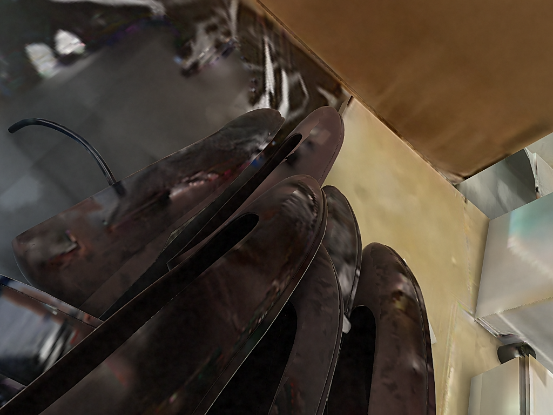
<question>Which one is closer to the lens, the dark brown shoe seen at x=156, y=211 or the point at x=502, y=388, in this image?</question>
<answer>The dark brown shoe seen at x=156, y=211.</answer>
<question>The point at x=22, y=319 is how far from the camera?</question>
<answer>Approximately 20.8 centimetres.</answer>
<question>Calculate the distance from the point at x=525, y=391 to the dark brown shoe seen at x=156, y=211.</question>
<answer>Approximately 36.6 centimetres.</answer>
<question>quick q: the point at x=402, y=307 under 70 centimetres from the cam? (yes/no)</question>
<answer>Yes.</answer>
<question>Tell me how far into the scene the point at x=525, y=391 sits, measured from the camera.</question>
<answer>Approximately 39.5 centimetres.</answer>
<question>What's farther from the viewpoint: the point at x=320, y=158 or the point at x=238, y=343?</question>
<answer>The point at x=320, y=158.</answer>
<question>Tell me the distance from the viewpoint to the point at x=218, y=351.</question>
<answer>Approximately 18.3 centimetres.</answer>
